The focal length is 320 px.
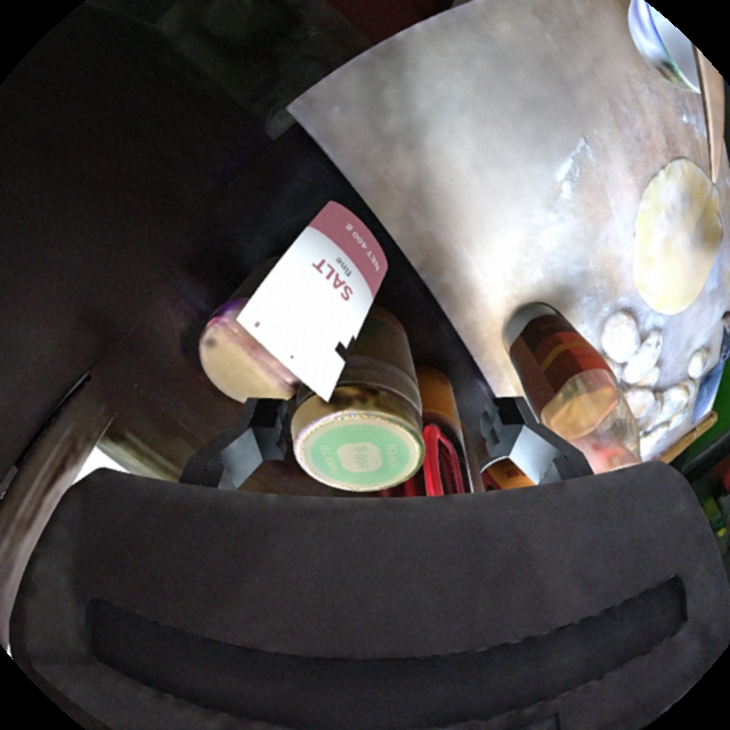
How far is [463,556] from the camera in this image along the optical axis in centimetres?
5.6

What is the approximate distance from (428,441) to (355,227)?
0.17 meters

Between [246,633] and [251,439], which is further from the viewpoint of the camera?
[251,439]

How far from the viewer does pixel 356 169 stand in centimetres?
21.0

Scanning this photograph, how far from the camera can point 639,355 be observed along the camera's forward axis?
28.5cm

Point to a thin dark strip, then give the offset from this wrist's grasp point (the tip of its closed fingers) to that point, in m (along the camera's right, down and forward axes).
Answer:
(49, 421), offset (-0.165, 0.011, -0.021)

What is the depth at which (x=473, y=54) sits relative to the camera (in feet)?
0.48

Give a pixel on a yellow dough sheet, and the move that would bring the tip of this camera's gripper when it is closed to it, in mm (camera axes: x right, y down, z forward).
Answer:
[673,254], offset (342, -142, 101)

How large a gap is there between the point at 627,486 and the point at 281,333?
0.17 metres

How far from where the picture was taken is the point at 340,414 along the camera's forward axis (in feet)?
0.57

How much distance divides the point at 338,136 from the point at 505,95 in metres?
0.14

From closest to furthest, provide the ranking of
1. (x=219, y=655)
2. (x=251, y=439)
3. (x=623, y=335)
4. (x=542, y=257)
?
(x=219, y=655), (x=251, y=439), (x=542, y=257), (x=623, y=335)

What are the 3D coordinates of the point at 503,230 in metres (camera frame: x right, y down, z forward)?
(0.118, -0.114, 0.235)

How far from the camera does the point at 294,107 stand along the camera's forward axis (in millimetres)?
178

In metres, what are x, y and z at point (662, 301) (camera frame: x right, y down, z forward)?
(0.360, -0.077, 0.258)

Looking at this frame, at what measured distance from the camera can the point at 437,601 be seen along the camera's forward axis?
1.91 inches

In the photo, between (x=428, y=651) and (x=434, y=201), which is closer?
(x=428, y=651)

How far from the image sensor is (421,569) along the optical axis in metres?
0.05
